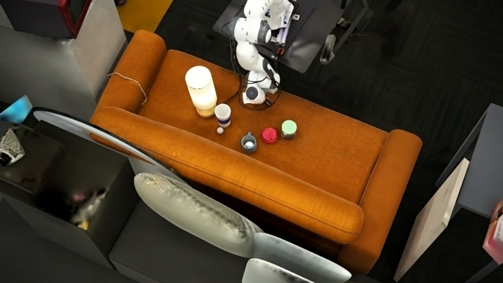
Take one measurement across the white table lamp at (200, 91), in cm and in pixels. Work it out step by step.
Real size ≈ 13.9 cm
Endpoints: (190, 95), (214, 87)
Size in the image = √((214 − 190)² + (95 − 87)²) = 25 px
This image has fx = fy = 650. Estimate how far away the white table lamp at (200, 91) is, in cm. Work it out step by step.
Distance = focal length × real size / size in the image = 650 × 13.9 / 25 = 361.4 cm
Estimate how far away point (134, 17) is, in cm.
465.3
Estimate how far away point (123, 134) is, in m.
3.31
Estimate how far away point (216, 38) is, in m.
4.58
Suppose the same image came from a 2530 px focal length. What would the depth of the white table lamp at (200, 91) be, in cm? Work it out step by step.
Distance = focal length × real size / size in the image = 2530 × 13.9 / 25 = 1406.7 cm
